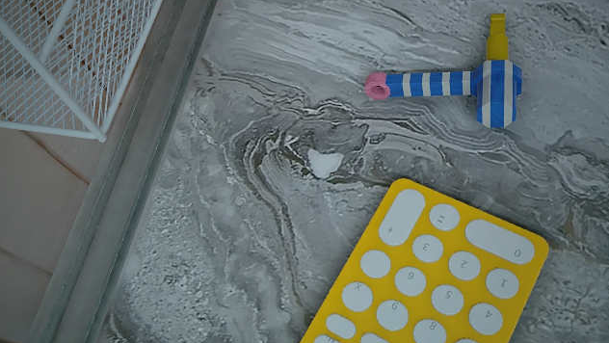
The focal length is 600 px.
the surface at (475, 236) z distance from camera - 30 centimeters.
the surface at (233, 90) camera depth - 38 centimeters.
depth of the surface at (176, 17) - 49 centimeters.
the surface at (193, 160) compared to the surface at (434, 197), nearer - The surface at (434, 197).
measured depth of the surface at (496, 291) - 28 centimeters.
